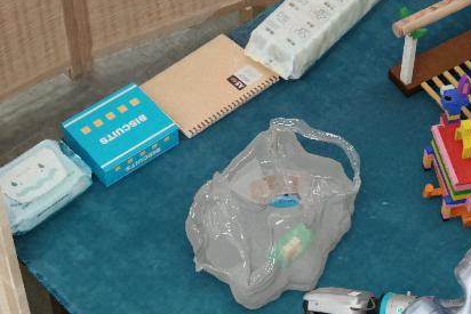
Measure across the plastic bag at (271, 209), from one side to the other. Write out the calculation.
Real span: about 24.0 cm
Edges: (213, 175), (334, 246)
Apparent span = sqrt((334 - 213)^2 + (246 - 175)^2) = 140 px
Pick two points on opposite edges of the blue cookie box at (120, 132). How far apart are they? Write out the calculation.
Real span: about 14.7 cm
Edges: (100, 100), (141, 166)
Apparent span = sqrt((141 - 100)^2 + (166 - 100)^2) = 78 px
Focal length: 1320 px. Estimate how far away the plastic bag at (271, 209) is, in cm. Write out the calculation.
Depth = focal length * real span / apparent span = 1320 * 24.0 / 140 = 226.3 cm
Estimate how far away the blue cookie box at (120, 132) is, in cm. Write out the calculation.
Depth = focal length * real span / apparent span = 1320 * 14.7 / 78 = 248.8 cm
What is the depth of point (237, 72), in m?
2.504
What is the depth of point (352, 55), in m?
2.556
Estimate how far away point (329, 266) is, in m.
2.232
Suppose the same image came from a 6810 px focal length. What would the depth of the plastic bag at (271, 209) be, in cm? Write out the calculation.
Depth = focal length * real span / apparent span = 6810 * 24.0 / 140 = 1167.4 cm
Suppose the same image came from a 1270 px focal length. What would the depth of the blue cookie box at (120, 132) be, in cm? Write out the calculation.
Depth = focal length * real span / apparent span = 1270 * 14.7 / 78 = 239.3 cm
